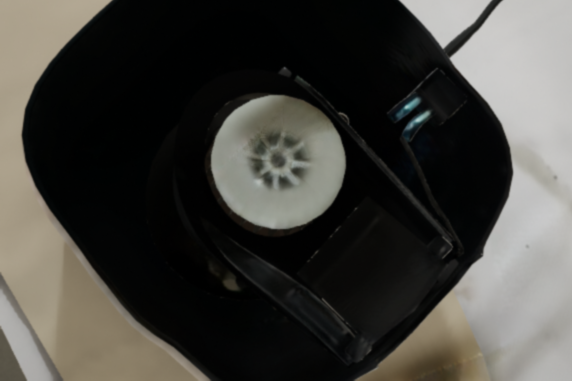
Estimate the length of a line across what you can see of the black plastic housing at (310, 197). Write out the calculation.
True span ≈ 8.1 cm
Opposite edges: (233, 273), (366, 144)
Span in the image = √((366 - 233)² + (273 - 144)²) = 185 px
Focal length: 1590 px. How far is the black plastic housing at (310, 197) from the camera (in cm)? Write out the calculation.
Distance = focal length · true span / span in the image = 1590 · 8.1 / 185 = 69.6 cm
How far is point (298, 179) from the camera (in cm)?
68.3
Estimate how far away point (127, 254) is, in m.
0.800
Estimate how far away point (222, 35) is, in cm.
82.2
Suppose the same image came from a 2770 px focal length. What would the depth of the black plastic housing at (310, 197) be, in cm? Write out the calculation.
Distance = focal length · true span / span in the image = 2770 · 8.1 / 185 = 121.3 cm
